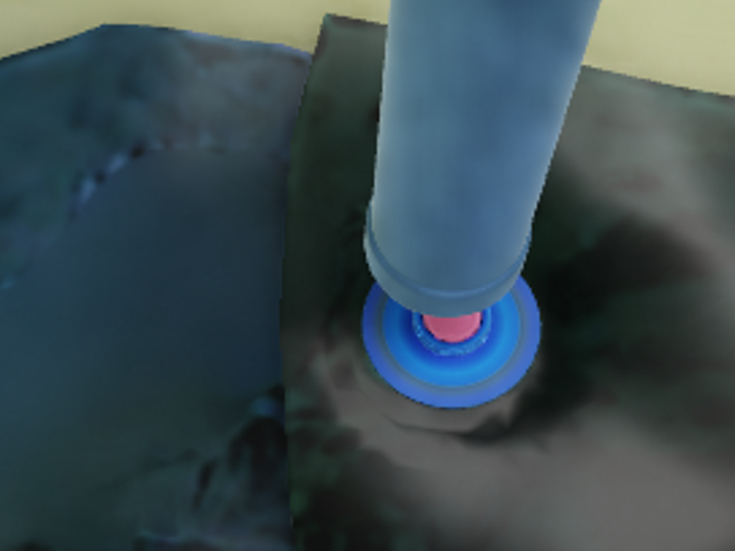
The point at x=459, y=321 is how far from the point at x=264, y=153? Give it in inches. About 3.2 in
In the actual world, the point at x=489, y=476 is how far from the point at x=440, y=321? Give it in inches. About 1.9 in
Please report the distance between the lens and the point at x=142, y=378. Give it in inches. About 16.0 in
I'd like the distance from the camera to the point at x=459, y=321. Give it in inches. About 16.0 in
